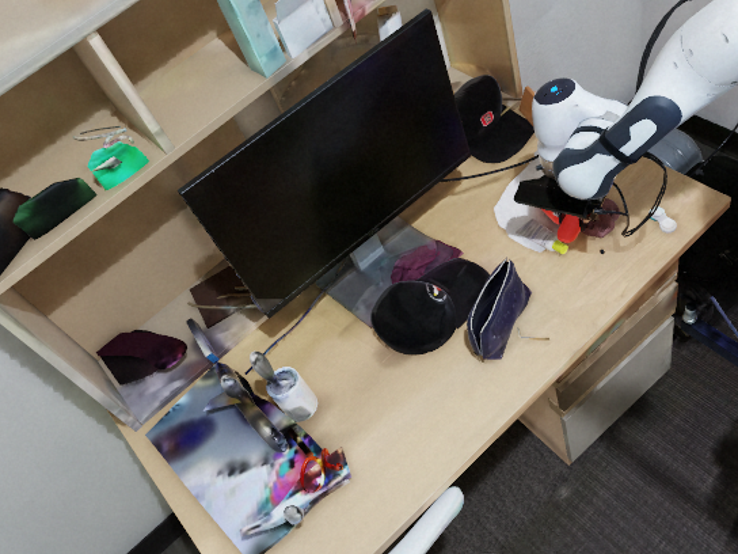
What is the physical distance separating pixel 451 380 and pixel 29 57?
0.90 m

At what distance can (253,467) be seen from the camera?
1.40m

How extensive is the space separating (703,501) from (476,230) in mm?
958

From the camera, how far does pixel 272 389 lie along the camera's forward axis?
138.6cm

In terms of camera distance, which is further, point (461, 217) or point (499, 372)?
point (461, 217)

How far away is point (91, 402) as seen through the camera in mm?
1762

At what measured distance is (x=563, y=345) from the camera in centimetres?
138.8

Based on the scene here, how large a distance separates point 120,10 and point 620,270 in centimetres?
101.4

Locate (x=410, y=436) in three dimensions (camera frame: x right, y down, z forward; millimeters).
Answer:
(77, 297, 1369)

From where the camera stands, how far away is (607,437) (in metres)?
2.04

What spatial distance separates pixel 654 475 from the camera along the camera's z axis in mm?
1946

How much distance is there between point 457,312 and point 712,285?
0.91 metres

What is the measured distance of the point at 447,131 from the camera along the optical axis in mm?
1434

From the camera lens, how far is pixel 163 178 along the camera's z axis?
1.53 meters

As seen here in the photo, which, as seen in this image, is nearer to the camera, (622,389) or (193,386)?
(193,386)

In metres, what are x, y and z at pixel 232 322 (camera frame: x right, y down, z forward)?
(-0.302, 0.100, 1.632)
